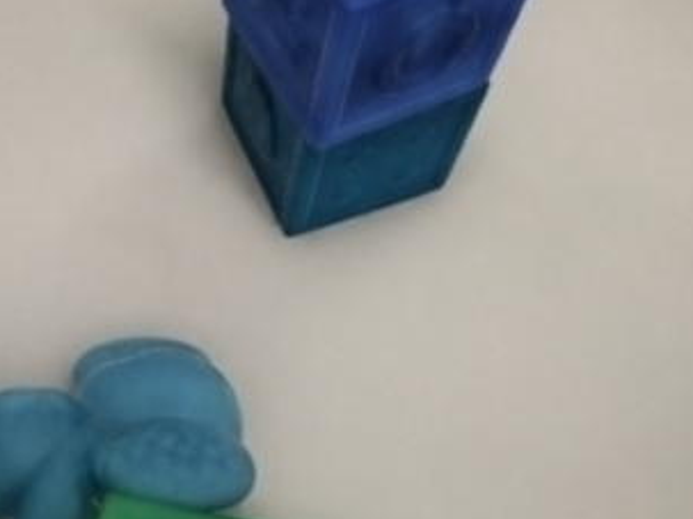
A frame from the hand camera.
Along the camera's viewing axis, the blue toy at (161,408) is 0.22 m out.
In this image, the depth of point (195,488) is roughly 0.20 m.
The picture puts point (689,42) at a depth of 0.35 m.
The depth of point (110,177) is 0.29 m.
